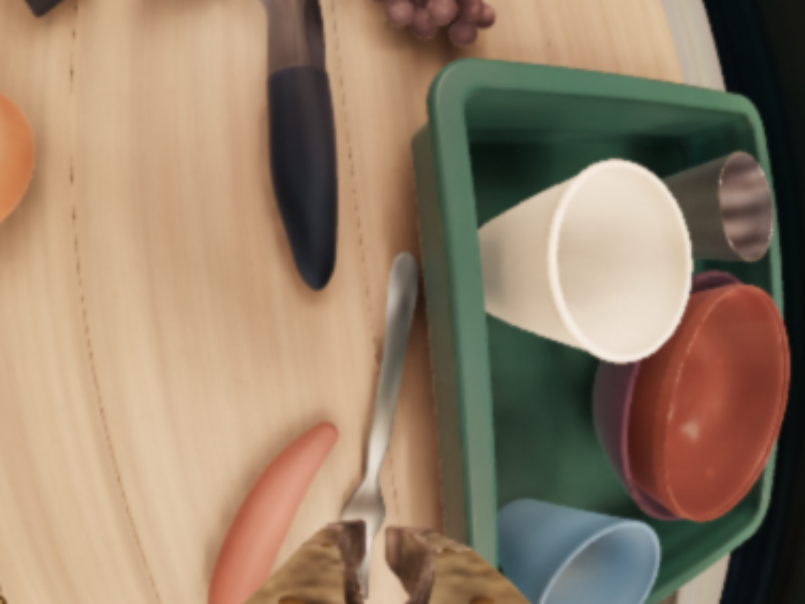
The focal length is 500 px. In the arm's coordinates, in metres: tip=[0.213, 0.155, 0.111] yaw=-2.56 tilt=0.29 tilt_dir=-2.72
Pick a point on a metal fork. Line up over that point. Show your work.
Metal fork: pixel (362, 497)
Going straight down, the gripper lands at: (333, 462)
Gap right in the image ≈ 0.014 m
Gap up in the image ≈ -0.020 m
Image right, in the arm's axes = (cos(yaw), sin(yaw)) = (cos(-2.56), sin(-2.56)) = (-0.836, -0.549)
Image up, in the arm's axes = (-sin(yaw), cos(yaw)) = (0.549, -0.836)
Move = gap right * image right + gap up * image up = 0.014 * (-0.836, -0.549) + (-0.020) * (0.549, -0.836) = (-0.023, 0.009) m
Goal = tip + move = (0.213, 0.155) + (-0.023, 0.009) = (0.190, 0.164) m
Distance to move = sqrt((-0.023)^2 + 0.009^2) = 0.025 m
Already lined up (within 0.02 m)? 0.025 >= 0.02, so no
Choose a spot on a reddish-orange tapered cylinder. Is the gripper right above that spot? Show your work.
Reddish-orange tapered cylinder: pixel (253, 517)
Going straight down, the gripper lands at: (333, 462)
Gap right in the image ≈ -0.047 m
Gap up in the image ≈ -0.018 m
Image right, in the arm's axes = (cos(yaw), sin(yaw)) = (cos(-2.56), sin(-2.56)) = (-0.836, -0.549)
Image up, in the arm's axes = (-sin(yaw), cos(yaw)) = (0.549, -0.836)
Move = gap right * image right + gap up * image up = -0.047 * (-0.836, -0.549) + (-0.018) * (0.549, -0.836) = (0.029, 0.041) m
Goal = tip + move = (0.213, 0.155) + (0.029, 0.041) = (0.242, 0.196) m
Distance to move = sqrt(0.029^2 + 0.041^2) = 0.050 m
Lined up (within 0.02 m)? 0.050 >= 0.02, so no
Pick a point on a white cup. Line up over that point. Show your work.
White cup: pixel (579, 262)
Going straight down, the gripper lands at: (333, 462)
Gap right in the image ≈ 0.137 m
Gap up in the image ≈ 0.111 m
Image right, in the arm's axes = (cos(yaw), sin(yaw)) = (cos(-2.56), sin(-2.56)) = (-0.836, -0.549)
Image up, in the arm's axes = (-sin(yaw), cos(yaw)) = (0.549, -0.836)
Move = gap right * image right + gap up * image up = 0.137 * (-0.836, -0.549) + 0.111 * (0.549, -0.836) = (-0.054, -0.168) m
Goal = tip + move = (0.213, 0.155) + (-0.054, -0.168) = (0.159, -0.013) m
Distance to move = sqrt((-0.054)^2 + (-0.168)^2) = 0.176 m
Already lined up (within 0.02 m)? 0.176 >= 0.02, so no
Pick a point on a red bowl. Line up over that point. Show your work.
Red bowl: pixel (703, 425)
Going straight down, the gripper lands at: (333, 462)
Gap right in the image ≈ 0.252 m
Gap up in the image ≈ -0.006 m (measured parallel to the ground, though from here the point appears above the landing spot)
Image right, in the arm's axes = (cos(yaw), sin(yaw)) = (cos(-2.56), sin(-2.56)) = (-0.836, -0.549)
Image up, in the arm's axes = (-sin(yaw), cos(yaw)) = (0.549, -0.836)
Move = gap right * image right + gap up * image up = 0.252 * (-0.836, -0.549) + (-0.006) * (0.549, -0.836) = (-0.214, -0.133) m
Goal = tip + move = (0.213, 0.155) + (-0.214, -0.133) = (-0.001, 0.022) m
Distance to move = sqrt((-0.214)^2 + (-0.133)^2) = 0.252 m
Already lined up (within 0.02 m)? 0.252 >= 0.02, so no
